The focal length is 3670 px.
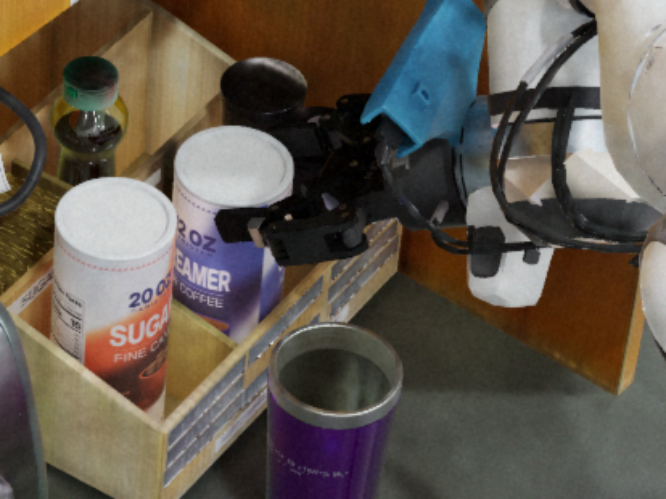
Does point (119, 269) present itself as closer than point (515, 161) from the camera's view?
No

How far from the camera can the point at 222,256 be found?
2349 mm

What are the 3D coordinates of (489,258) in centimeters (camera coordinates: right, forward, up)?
(9.5, 222.5, -0.5)

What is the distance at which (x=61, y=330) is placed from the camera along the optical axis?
2.336 meters

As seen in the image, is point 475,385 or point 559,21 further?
point 475,385

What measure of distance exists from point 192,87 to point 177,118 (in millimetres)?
35

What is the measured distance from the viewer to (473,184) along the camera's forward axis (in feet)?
7.311

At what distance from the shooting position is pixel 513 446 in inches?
96.30

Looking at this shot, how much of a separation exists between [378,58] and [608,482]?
0.321 metres

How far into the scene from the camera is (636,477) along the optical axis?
7.986ft

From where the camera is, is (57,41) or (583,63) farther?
(57,41)

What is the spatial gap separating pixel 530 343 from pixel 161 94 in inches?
12.39

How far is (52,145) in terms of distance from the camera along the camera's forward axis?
2485 mm

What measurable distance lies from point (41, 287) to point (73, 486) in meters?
0.132

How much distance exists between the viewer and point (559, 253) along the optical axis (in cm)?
244.8

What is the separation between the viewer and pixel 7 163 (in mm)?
2437

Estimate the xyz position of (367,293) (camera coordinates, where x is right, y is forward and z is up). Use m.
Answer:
(0.024, 2.521, -0.030)

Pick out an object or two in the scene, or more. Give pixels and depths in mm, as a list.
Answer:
- purple tumbler [351, 377]: 2313 mm
- green capped jar [81, 136]: 2415 mm
